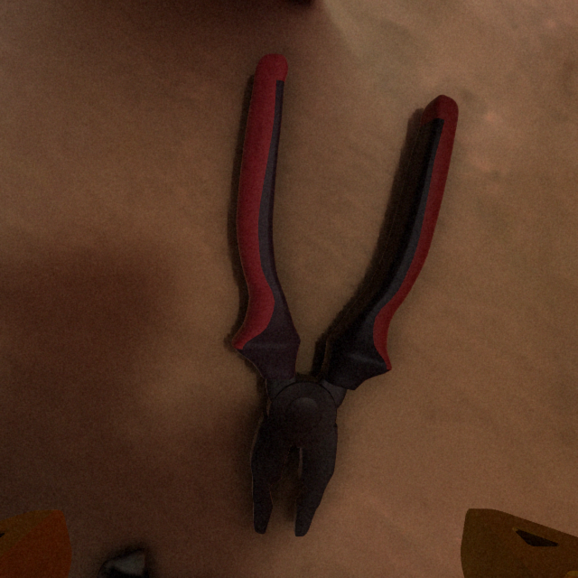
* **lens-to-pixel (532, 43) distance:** 181 mm
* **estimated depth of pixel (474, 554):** 76 mm
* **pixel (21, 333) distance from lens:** 165 mm
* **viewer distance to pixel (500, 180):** 185 mm
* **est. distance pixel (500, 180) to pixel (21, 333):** 212 mm
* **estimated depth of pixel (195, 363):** 175 mm
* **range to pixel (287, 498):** 186 mm
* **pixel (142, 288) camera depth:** 169 mm
